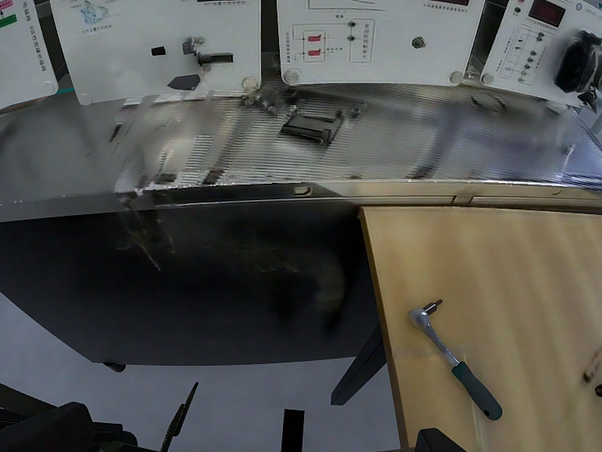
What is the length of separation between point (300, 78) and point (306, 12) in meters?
0.12

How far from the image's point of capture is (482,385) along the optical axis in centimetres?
30.1

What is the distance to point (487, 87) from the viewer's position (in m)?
0.63

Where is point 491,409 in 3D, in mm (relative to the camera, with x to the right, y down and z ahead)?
(196, 190, 285)

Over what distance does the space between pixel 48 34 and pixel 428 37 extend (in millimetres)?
712

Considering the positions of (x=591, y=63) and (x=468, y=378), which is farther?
(x=591, y=63)

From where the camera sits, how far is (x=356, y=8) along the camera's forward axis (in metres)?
0.45

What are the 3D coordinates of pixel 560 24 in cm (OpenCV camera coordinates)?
(46.6, -38.1, 43.2)

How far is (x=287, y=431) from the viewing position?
0.87m

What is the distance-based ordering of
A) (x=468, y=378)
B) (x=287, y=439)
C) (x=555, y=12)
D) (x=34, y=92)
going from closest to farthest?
1. (x=468, y=378)
2. (x=555, y=12)
3. (x=34, y=92)
4. (x=287, y=439)

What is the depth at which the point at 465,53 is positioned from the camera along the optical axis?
50.6cm

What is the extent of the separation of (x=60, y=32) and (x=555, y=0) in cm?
83.6

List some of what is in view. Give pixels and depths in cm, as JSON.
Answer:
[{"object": "ratchet wrench", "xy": [491, 406], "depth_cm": 28.6}]

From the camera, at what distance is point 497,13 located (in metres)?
0.49

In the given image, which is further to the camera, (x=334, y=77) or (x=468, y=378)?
(x=334, y=77)

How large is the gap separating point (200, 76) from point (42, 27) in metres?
0.38

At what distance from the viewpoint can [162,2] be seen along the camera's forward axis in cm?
41.1

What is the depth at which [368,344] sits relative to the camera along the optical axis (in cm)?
58.3
